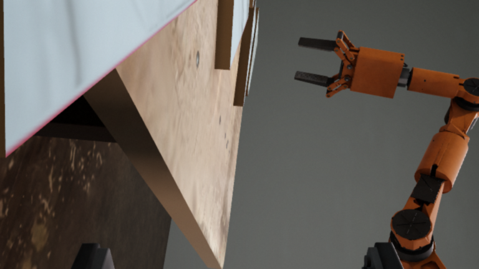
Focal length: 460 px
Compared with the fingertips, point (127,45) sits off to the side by 3.7 cm to the left.
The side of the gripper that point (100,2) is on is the left.
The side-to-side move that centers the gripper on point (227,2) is 1.1 cm to the left.
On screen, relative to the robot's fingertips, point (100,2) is higher.
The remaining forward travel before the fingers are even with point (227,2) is 36.8 cm.
